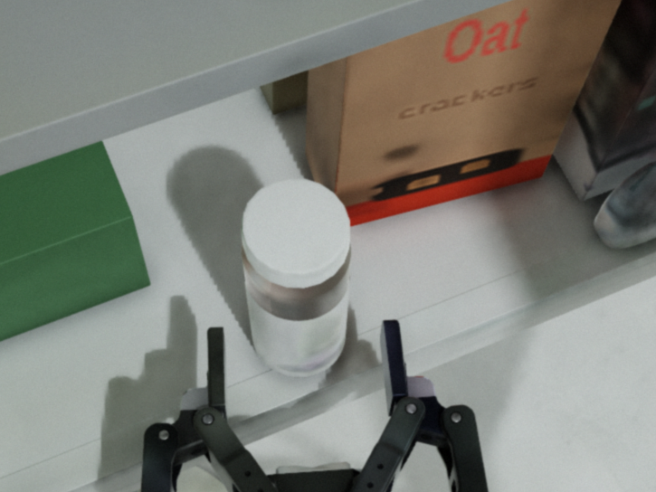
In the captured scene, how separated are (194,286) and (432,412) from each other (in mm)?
158

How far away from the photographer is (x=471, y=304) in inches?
22.35

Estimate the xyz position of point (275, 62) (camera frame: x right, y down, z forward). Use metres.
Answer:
(-0.016, -0.055, 0.328)

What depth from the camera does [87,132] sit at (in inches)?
12.56

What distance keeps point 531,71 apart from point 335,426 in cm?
65.3

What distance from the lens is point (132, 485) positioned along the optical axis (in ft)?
1.824

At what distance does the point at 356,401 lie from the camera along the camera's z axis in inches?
43.23

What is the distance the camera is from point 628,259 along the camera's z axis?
0.582m

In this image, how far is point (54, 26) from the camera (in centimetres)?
32.1

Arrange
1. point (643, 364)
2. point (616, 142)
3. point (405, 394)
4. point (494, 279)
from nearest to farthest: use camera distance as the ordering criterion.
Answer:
point (405, 394), point (616, 142), point (494, 279), point (643, 364)

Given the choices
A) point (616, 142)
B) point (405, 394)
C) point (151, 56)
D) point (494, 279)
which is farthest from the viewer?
point (494, 279)

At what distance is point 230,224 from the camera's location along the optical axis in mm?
581

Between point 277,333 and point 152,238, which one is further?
point 152,238

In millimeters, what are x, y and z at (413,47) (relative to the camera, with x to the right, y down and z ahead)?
(34, -80, 443)

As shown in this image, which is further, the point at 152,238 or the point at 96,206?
the point at 152,238

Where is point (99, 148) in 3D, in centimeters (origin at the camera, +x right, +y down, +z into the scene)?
(-10.5, -4.5, 50.6)

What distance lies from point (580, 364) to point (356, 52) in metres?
0.840

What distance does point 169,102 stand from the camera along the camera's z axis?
323 mm

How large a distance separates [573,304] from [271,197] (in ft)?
0.762

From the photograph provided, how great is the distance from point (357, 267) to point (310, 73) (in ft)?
0.357

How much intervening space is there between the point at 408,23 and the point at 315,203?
4.80 inches

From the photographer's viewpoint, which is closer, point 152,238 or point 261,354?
point 261,354

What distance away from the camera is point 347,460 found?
1072mm
